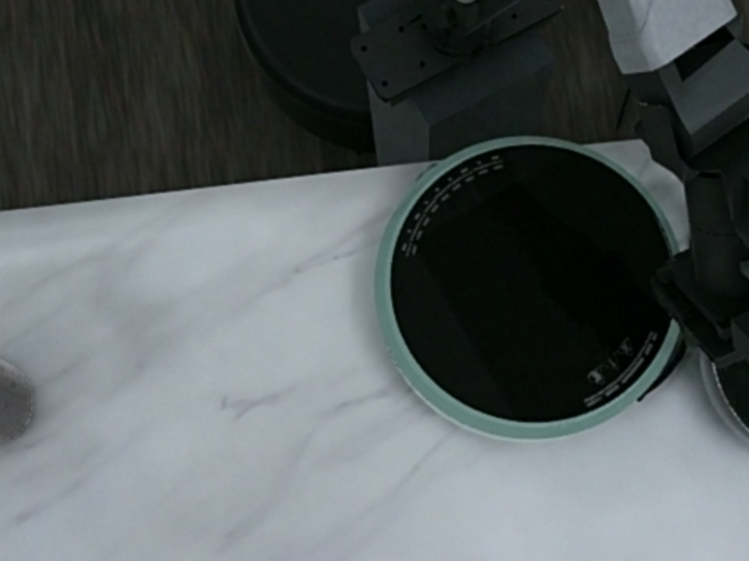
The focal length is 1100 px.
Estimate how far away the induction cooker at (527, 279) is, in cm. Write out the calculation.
Actual size ≈ 26.5 cm
Endpoints: (527, 137), (527, 441)
Apparent size = 441 - 137 = 304 px
Depth = focal length * actual size / apparent size = 1100 * 26.5 / 304 = 95.9 cm
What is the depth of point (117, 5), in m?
1.818
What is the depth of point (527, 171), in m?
0.955
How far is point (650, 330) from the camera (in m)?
0.932
